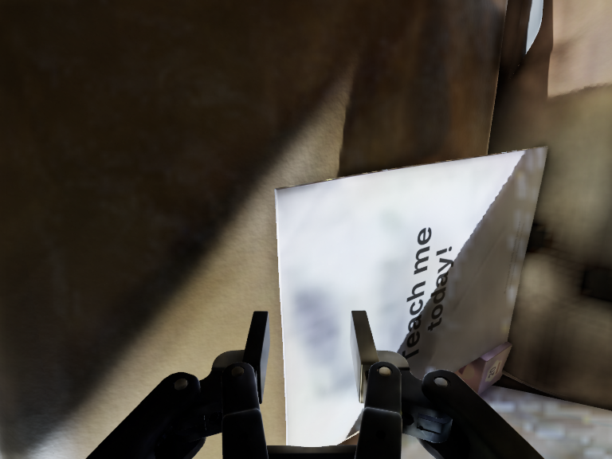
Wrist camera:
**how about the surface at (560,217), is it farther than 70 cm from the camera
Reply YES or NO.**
NO

